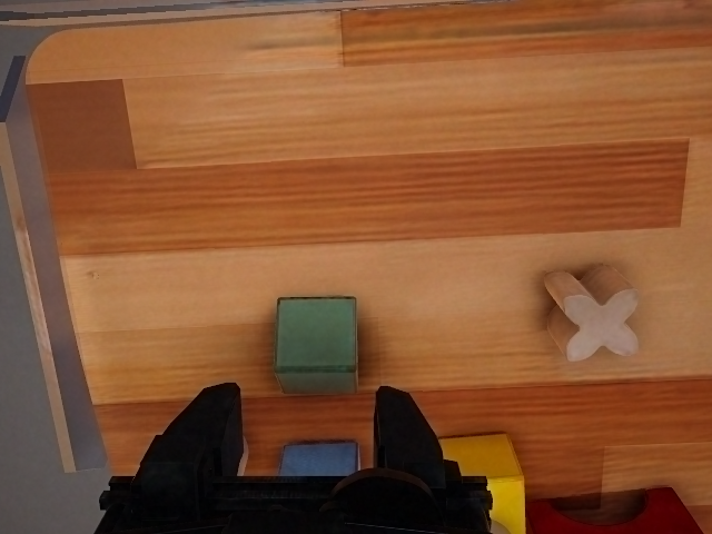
> please estimate depth for the green triangular block at (314, 349)
Answer in a sentence.
From where the picture was taken, the green triangular block at (314, 349) is about 23.5 cm away.
> Tell me how far into the scene the surface at (169, 343) sits, measured from the camera. Answer in a sentence.
By my estimate, the surface at (169, 343) is 25.2 cm from the camera.
> If you measured straight from the surface at (312, 518) to the green triangular block at (314, 349) with a ruler, what would you get? Answer in a sentence.
The direct distance between the surface at (312, 518) and the green triangular block at (314, 349) works out to 9.1 cm.
> How far does the surface at (139, 483) lie from the point of view of this shot? Answer in a sentence.
The estimated depth of the surface at (139, 483) from the camera is 16.8 cm.
> Verify: the surface at (312, 518) has smaller depth from the camera than the surface at (650, 411).
yes
> What's the camera depth reading for the surface at (455, 19)? Answer in a sentence.
The surface at (455, 19) is at a depth of 21.3 cm.
> Kindly provide the distance between the surface at (455, 19) and the surface at (169, 343). Answer in a sentence.
The straight-line distance between the surface at (455, 19) and the surface at (169, 343) is 15.5 cm.
